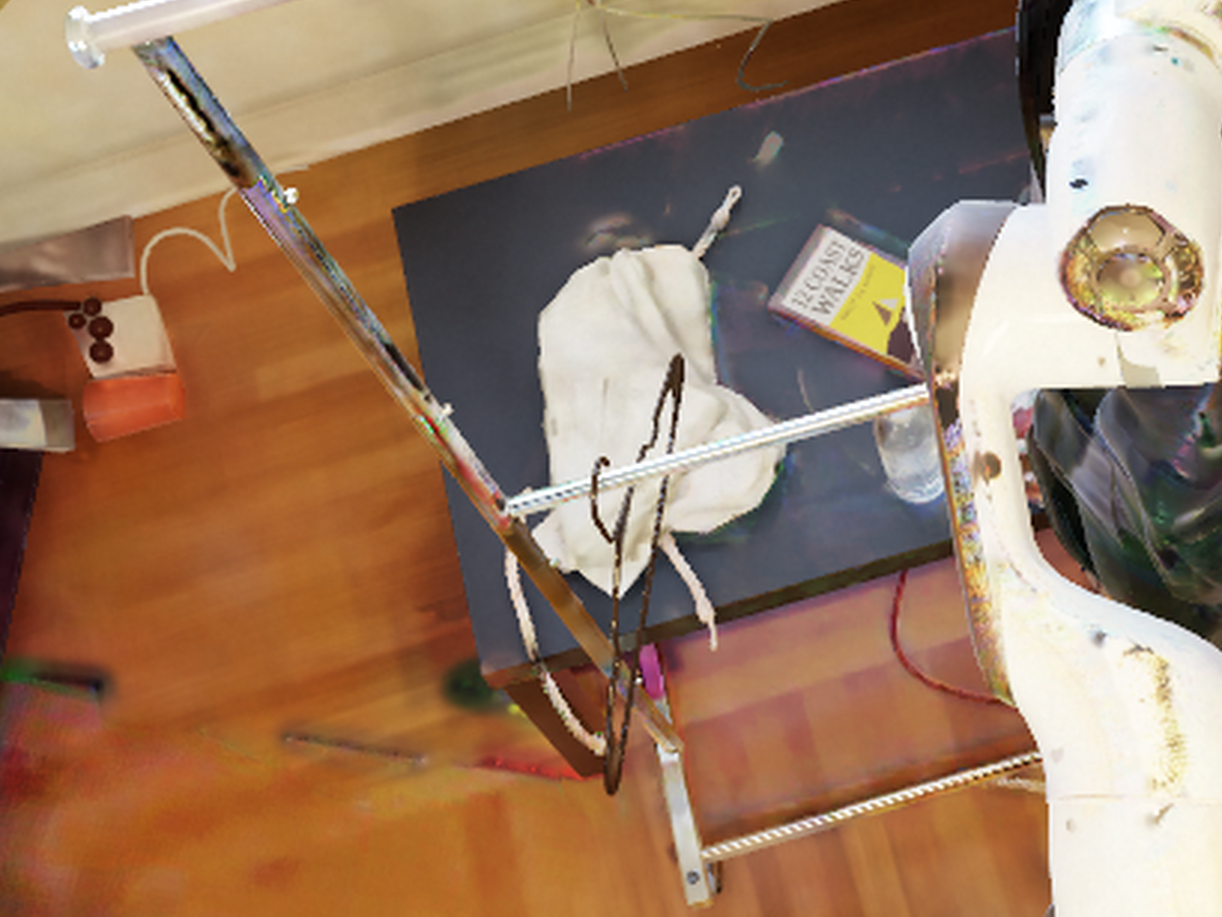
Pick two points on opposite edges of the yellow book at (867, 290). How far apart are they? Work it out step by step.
Real size ~ 11.1 cm
Edges: (843, 346), (884, 252)
Size in the image = sqrt((884 - 843)**2 + (346 - 252)**2) = 103 px
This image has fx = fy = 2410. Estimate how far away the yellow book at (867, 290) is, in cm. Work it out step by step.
Depth = focal length * real size / size in the image = 2410 * 11.1 / 103 = 259.7 cm
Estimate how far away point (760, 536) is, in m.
2.44
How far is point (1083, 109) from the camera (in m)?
1.17
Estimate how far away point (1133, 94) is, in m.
1.17
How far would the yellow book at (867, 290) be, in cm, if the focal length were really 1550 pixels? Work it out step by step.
Depth = focal length * real size / size in the image = 1550 * 11.1 / 103 = 167.0 cm
